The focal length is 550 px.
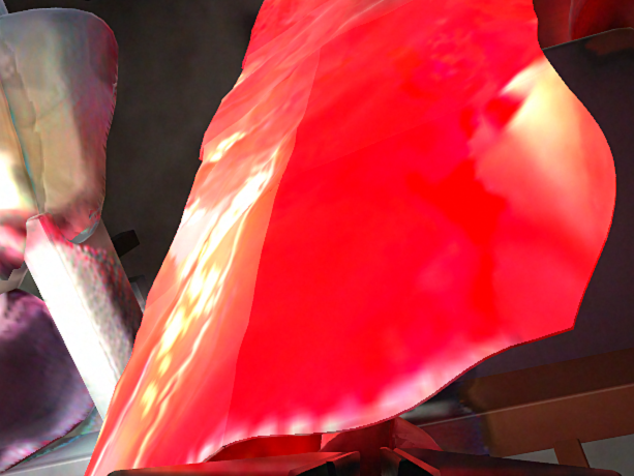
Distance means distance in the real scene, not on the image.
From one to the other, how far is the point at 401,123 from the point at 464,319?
0.195ft

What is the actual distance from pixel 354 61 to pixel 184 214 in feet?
0.267

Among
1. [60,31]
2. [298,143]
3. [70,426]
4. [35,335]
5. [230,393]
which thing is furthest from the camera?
[70,426]

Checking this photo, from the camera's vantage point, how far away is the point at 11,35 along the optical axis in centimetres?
34.7

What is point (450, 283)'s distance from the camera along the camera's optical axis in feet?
0.269

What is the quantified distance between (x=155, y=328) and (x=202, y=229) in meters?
0.034

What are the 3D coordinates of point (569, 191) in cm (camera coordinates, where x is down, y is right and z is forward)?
(-0.7, 3.9, 8.2)

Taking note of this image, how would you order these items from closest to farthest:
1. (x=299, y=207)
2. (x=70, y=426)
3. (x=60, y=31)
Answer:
(x=299, y=207), (x=60, y=31), (x=70, y=426)

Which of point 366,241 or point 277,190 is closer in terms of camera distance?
point 366,241

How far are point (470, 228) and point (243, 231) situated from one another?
0.203 feet

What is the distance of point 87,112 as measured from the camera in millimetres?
357

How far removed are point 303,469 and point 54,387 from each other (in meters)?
0.390

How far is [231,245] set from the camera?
136 millimetres

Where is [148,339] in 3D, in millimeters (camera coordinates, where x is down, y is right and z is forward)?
(27, -44, 152)

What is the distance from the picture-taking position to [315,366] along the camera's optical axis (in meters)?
0.086

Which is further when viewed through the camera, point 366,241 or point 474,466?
point 366,241

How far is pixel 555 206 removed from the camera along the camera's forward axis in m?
0.081

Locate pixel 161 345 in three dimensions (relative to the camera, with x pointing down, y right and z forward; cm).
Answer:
(2.6, -3.8, 14.1)

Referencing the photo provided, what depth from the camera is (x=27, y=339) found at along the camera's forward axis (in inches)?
15.02

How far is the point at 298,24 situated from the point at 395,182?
0.609 ft

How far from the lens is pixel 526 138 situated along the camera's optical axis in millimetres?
96

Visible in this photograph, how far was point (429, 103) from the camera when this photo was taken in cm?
12.3

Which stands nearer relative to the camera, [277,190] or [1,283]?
[277,190]
